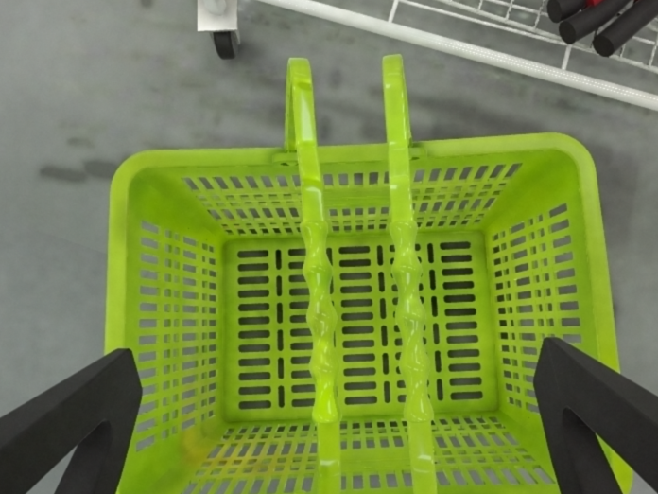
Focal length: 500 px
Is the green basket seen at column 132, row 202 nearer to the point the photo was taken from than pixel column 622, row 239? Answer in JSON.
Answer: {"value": true}
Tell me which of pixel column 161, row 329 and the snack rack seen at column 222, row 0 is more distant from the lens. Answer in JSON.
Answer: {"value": "snack rack seen at column 222, row 0"}
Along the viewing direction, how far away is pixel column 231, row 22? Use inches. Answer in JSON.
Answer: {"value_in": 20.3}
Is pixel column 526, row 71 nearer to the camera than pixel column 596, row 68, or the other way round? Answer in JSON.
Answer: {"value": "pixel column 526, row 71"}
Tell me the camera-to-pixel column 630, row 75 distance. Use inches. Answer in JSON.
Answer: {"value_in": 21.6}
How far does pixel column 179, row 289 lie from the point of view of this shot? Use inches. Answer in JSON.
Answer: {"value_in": 17.0}
